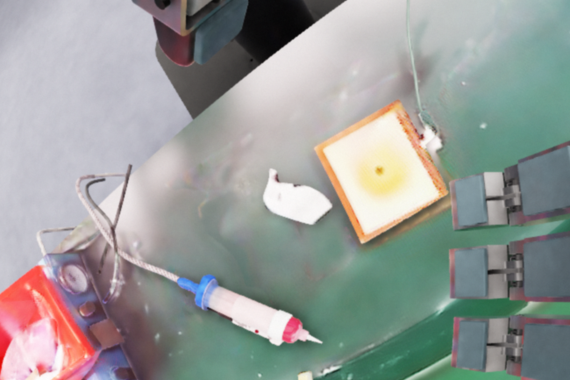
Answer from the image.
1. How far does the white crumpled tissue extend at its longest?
about 7 cm
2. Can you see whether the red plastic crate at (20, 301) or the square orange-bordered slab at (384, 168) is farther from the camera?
the red plastic crate
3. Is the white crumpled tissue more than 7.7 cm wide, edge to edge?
no
